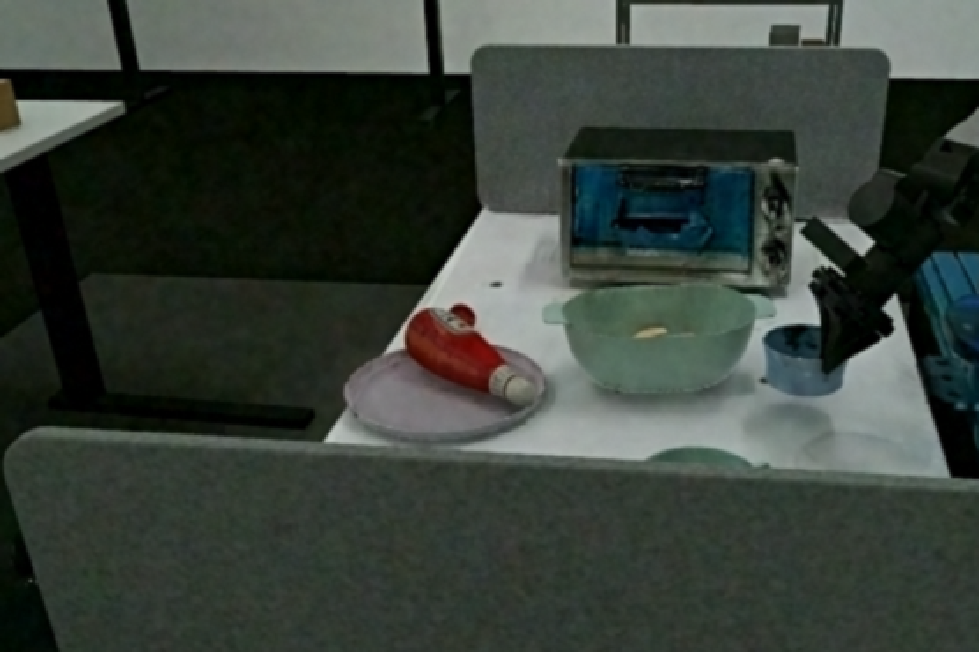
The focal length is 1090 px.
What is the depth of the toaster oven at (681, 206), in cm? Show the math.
Physical size: about 37.5 cm
Edge pixels: (558, 204), (795, 209)
Size in pixels = sqrt((795 - 558)^2 + (209 - 204)^2) = 237 px
Distance = focal length * physical size / size in pixels = 1090 * 37.5 / 237 = 172.5 cm
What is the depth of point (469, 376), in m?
1.45
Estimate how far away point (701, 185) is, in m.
1.66
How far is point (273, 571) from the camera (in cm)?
76.7
